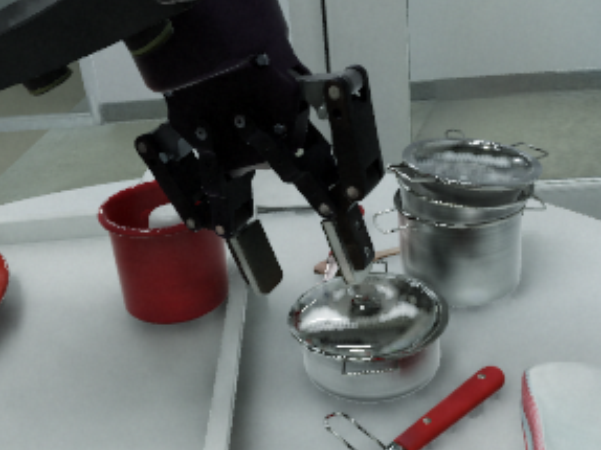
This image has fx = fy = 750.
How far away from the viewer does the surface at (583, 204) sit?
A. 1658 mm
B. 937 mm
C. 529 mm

A

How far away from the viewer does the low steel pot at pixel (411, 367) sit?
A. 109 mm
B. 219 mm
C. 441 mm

C

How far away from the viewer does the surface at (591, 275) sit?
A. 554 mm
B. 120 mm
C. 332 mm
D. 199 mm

A

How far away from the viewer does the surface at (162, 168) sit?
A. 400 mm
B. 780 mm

A

